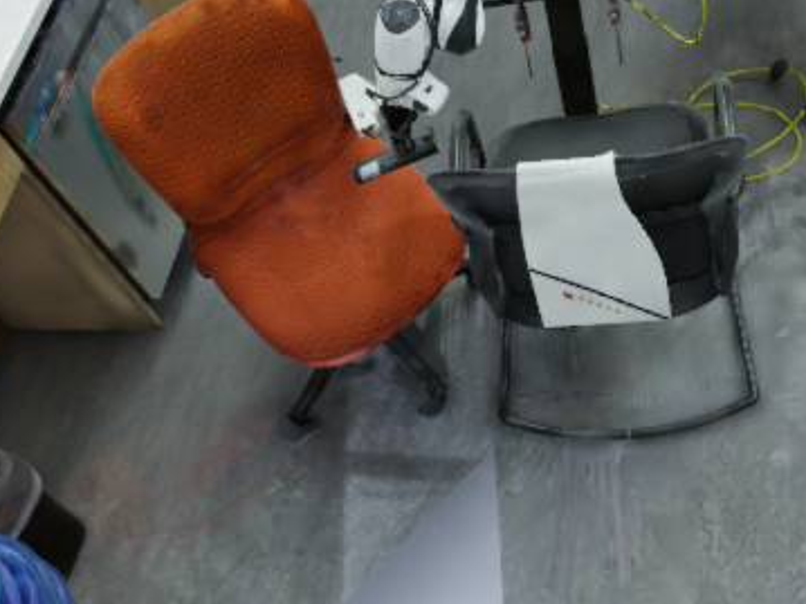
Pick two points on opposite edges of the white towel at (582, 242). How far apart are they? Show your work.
Real size: about 21.1 cm
Opposite edges: (525, 250), (646, 234)
Apparent size = sqrt((646 - 525)^2 + (250 - 234)^2) = 122 px
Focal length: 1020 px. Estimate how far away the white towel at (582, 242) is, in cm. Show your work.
Distance from the camera = focal length * real size / apparent size = 1020 * 21.1 / 122 = 176.4 cm
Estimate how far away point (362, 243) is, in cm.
225.4
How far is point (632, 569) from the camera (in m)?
2.24
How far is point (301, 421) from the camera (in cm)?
256.1
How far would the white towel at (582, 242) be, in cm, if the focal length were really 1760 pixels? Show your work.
Distance from the camera = focal length * real size / apparent size = 1760 * 21.1 / 122 = 304.4 cm
